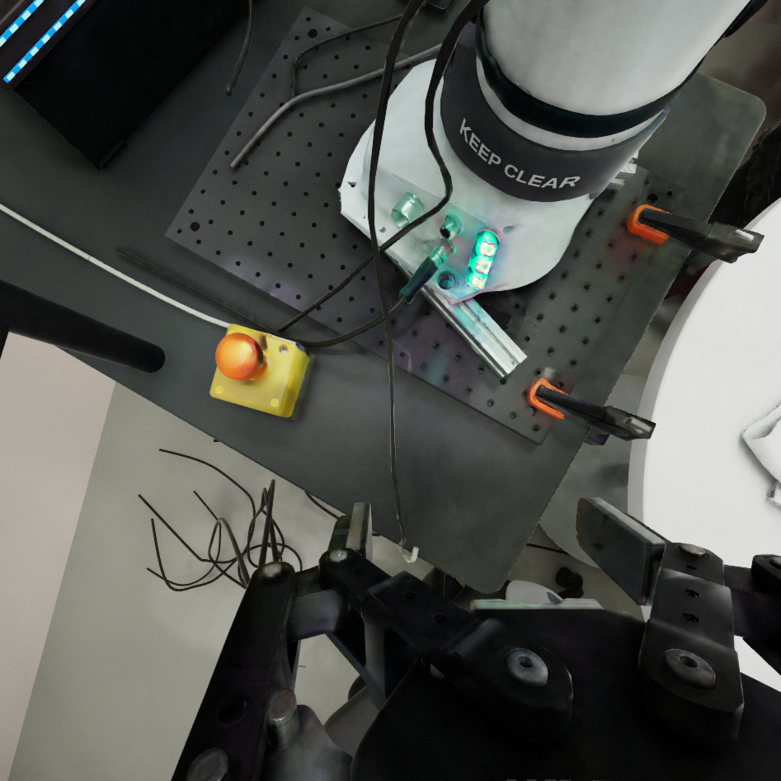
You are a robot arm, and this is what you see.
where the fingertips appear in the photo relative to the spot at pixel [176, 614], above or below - Above.
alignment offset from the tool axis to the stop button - Left by 14.6 centimetres, up by 5.7 centimetres.
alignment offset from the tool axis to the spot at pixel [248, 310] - Left by 18.8 centimetres, up by 11.1 centimetres.
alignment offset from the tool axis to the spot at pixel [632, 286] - Right by 22.0 centimetres, up by 13.3 centimetres.
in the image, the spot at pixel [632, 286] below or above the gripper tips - Above.
